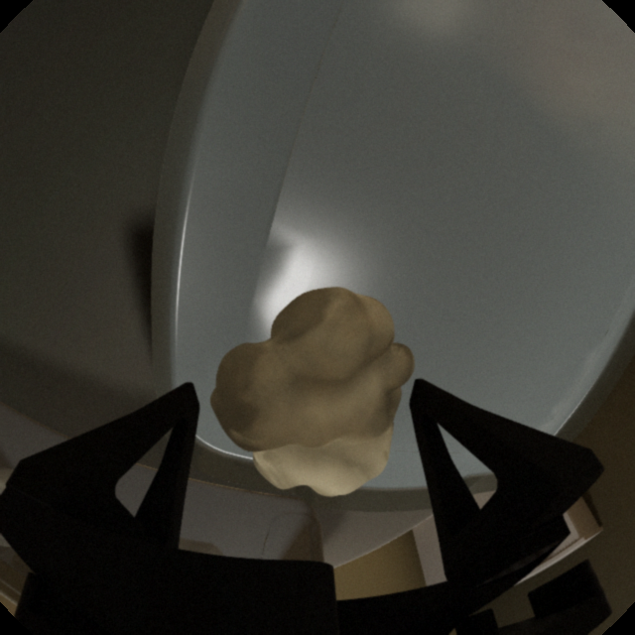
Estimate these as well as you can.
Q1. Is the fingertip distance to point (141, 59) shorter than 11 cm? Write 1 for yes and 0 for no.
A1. 0

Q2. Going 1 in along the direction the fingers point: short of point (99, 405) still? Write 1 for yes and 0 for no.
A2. 0

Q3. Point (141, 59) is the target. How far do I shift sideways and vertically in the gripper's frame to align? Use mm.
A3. 58 left / 134 up

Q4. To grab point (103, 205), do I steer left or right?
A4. left

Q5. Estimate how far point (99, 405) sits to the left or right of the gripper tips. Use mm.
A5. 122 left

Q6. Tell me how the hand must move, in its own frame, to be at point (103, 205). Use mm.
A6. 78 left / 78 up / 14 forward

